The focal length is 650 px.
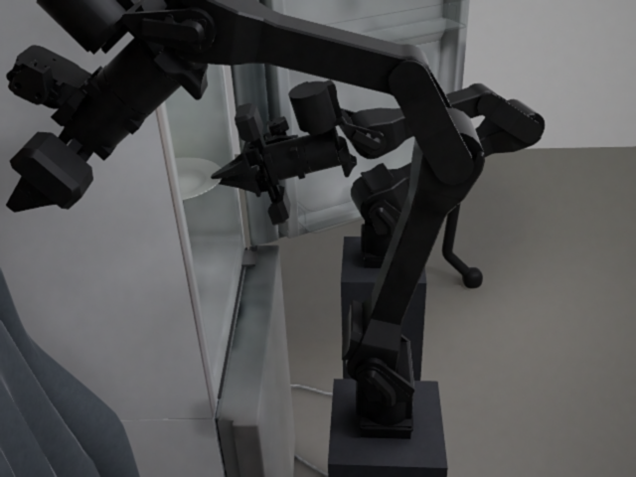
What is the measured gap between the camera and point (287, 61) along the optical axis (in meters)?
0.562

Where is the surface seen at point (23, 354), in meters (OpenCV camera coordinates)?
(-0.288, 0.113, 0.640)

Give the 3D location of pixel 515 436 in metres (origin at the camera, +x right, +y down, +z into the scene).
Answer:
(0.539, 0.542, 1.789)

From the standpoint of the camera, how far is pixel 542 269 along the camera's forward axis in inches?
95.83

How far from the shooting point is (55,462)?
0.632 meters

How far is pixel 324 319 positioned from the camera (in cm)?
224.1

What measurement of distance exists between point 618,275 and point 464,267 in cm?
57.9

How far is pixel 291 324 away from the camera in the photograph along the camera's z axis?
87.60 inches

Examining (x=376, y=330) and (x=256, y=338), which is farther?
(x=256, y=338)

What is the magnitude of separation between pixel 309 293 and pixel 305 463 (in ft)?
2.454

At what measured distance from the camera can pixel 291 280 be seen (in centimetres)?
243.7

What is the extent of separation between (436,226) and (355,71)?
176 mm

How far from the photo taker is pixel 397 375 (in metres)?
0.728

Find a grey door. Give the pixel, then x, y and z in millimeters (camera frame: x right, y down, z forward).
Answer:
[260,328], at (-105, 165, 1198)

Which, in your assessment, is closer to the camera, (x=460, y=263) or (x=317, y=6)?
(x=317, y=6)

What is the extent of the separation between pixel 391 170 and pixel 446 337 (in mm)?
1202

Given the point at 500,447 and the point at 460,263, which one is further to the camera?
the point at 460,263

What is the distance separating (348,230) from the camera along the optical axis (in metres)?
2.722
